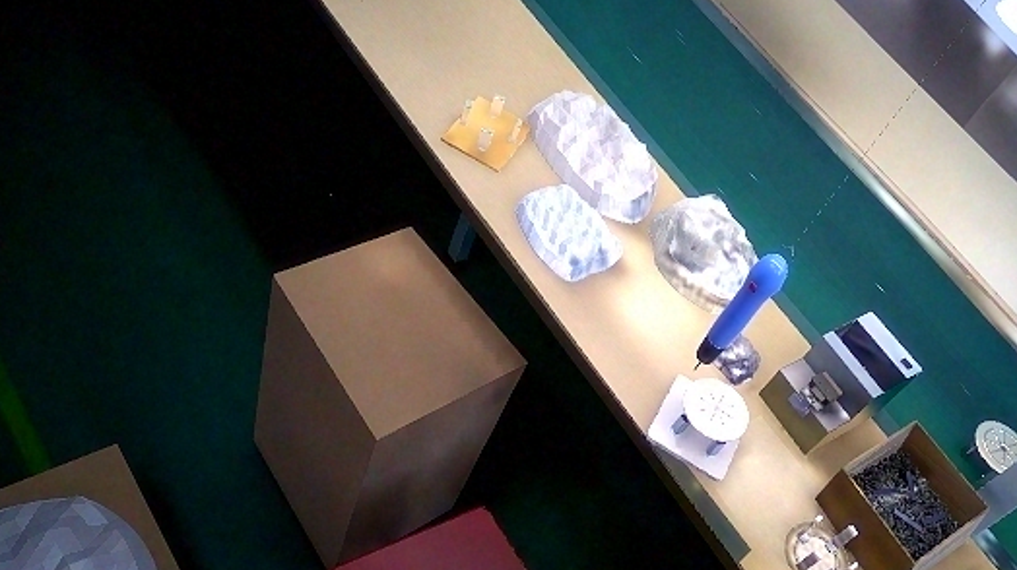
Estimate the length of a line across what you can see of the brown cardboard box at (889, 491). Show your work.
Actual size ≈ 20.0 cm
Edge pixels: (861, 454), (941, 560)
Size in pixels = √((941 − 861)² + (560 − 454)²) = 133 px
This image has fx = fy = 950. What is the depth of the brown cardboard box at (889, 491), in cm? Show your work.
Distance from the camera = focal length × actual size ÷ size in pixels = 950 × 20.0 ÷ 133 = 142.9 cm
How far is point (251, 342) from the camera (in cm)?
218.1
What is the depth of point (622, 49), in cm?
200.3
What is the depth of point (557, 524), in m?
2.179
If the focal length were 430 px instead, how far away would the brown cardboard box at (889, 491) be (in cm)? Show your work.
Distance from the camera = focal length × actual size ÷ size in pixels = 430 × 20.0 ÷ 133 = 64.7 cm
